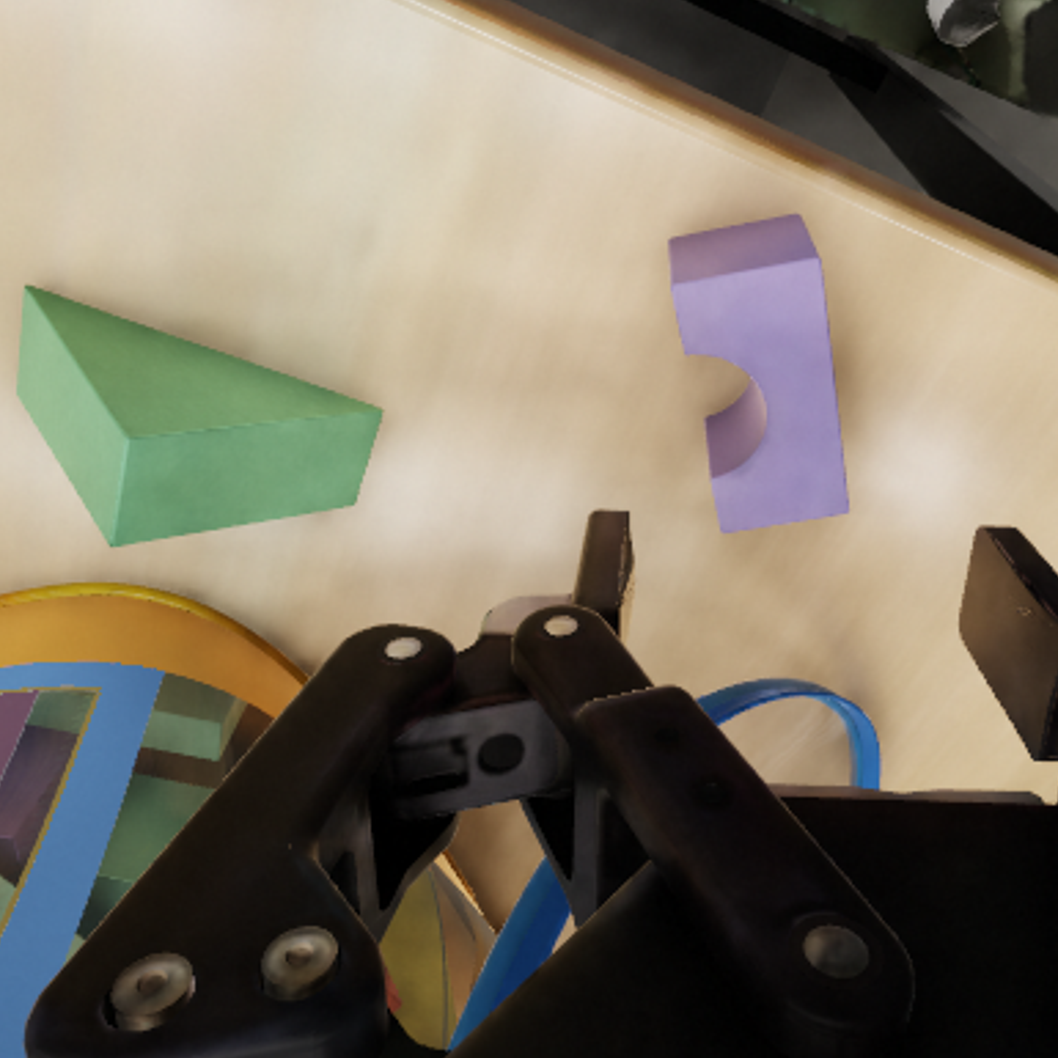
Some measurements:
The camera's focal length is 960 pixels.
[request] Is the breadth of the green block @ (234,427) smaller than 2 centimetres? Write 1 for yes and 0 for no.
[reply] 0
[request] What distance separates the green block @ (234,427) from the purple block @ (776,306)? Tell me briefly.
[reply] I'd say 14.6 centimetres.
